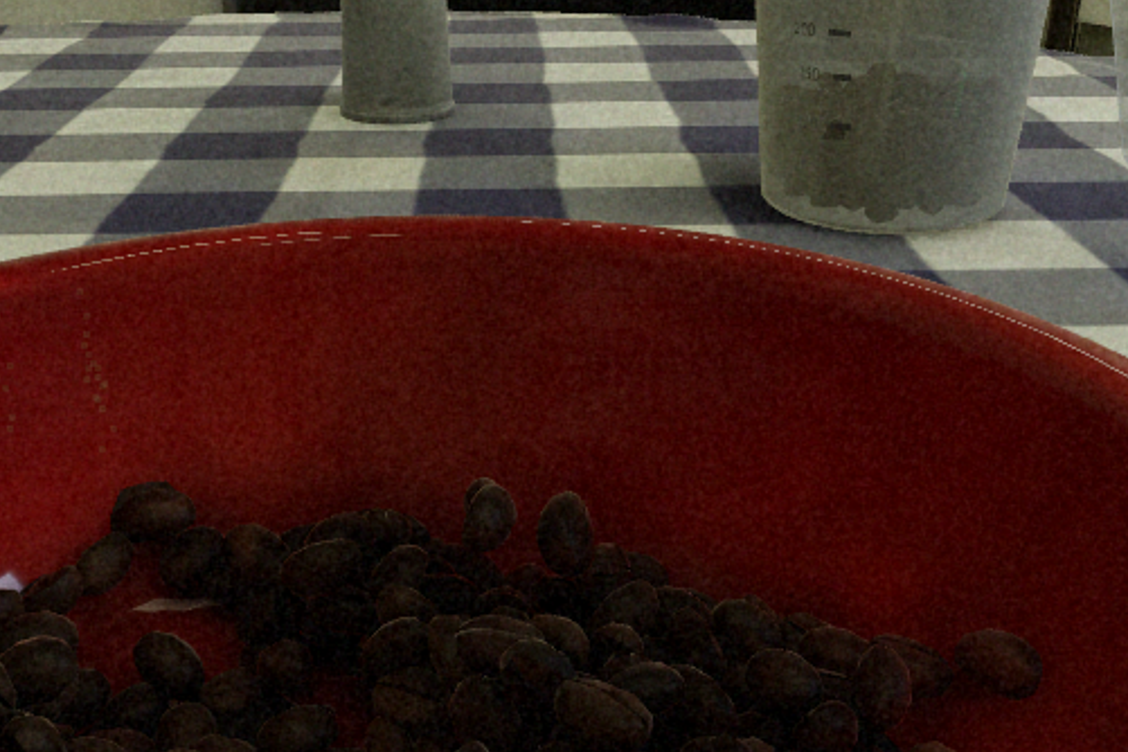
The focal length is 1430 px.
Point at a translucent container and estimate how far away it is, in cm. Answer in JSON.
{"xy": [867, 57], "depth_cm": 35.7}
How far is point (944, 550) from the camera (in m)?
0.162
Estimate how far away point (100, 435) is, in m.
0.186
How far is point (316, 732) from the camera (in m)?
0.161
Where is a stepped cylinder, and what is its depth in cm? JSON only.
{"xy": [388, 12], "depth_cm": 49.4}
